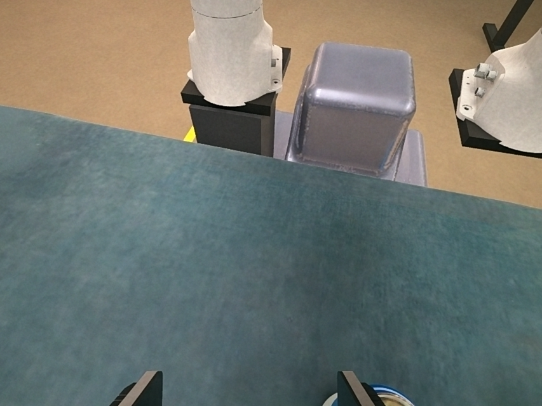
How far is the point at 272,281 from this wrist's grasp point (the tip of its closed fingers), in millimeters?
216

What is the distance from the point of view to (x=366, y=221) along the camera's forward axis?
42.0 centimetres

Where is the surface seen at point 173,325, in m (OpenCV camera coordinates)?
(-0.110, 0.138, 0.335)

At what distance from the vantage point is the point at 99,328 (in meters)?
0.331

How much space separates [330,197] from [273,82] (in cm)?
26.6

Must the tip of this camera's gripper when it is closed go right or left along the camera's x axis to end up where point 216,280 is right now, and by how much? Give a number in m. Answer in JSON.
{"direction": "left", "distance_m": 0.056}

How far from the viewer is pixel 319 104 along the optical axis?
0.557 metres

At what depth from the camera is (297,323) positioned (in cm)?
34.0

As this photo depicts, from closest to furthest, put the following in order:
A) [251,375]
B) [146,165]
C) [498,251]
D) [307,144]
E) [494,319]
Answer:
1. [251,375]
2. [494,319]
3. [498,251]
4. [146,165]
5. [307,144]

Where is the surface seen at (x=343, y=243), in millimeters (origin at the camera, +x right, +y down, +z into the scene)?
(96, 53, 400)

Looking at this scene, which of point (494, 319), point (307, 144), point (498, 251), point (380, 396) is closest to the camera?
point (380, 396)

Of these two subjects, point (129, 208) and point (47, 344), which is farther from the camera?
point (129, 208)

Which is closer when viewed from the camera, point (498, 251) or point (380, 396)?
point (380, 396)

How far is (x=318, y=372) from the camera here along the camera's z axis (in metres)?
0.313

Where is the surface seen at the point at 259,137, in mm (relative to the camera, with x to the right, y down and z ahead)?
(-23, -127, 583)

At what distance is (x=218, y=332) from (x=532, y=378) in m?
0.329

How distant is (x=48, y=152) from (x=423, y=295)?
59.2cm

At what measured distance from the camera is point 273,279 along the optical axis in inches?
14.52

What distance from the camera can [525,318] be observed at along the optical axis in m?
0.351

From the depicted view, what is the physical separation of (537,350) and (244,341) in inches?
12.47

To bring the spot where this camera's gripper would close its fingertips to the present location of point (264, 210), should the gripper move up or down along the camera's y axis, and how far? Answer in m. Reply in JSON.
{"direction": "up", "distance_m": 0.082}

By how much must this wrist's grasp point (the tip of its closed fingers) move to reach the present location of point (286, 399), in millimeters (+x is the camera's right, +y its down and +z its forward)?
(25, 103, 146)

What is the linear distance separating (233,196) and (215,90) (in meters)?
0.210

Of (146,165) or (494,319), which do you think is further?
(146,165)

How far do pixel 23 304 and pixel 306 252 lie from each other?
34.4 centimetres

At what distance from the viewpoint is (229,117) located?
0.558 meters

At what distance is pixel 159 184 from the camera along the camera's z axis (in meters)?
0.450
